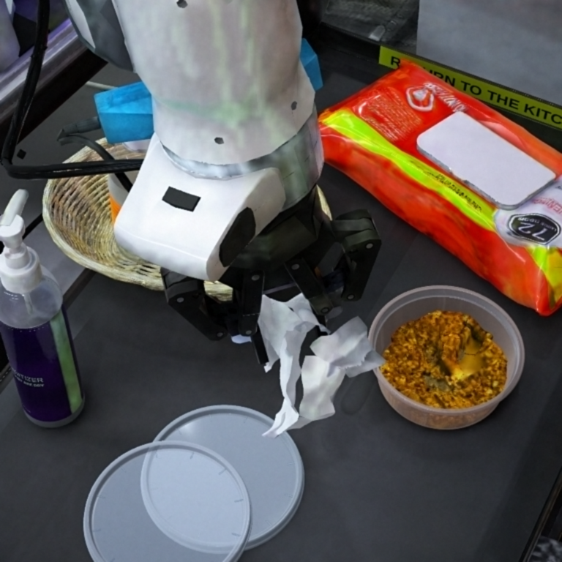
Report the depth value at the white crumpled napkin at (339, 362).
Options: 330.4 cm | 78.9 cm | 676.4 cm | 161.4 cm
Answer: 78.9 cm
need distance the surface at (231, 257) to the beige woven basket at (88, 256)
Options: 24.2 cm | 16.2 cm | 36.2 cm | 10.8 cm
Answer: 36.2 cm
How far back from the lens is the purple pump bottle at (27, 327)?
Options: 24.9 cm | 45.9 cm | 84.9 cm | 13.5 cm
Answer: 84.9 cm
